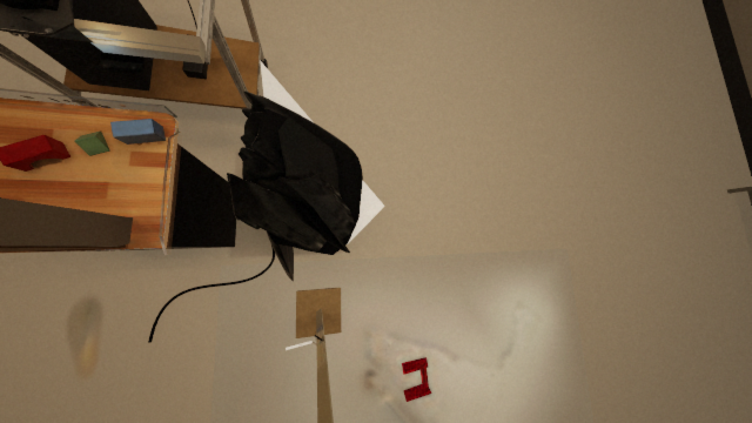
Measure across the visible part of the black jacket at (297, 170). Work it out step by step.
Actual size ≈ 33.3 cm
Edge pixels: (279, 261), (308, 119)
Size in the image = √((308 - 279)² + (261 - 119)²) = 145 px
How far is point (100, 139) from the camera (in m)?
0.395
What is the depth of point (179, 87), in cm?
78.6
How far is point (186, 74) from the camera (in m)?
0.783
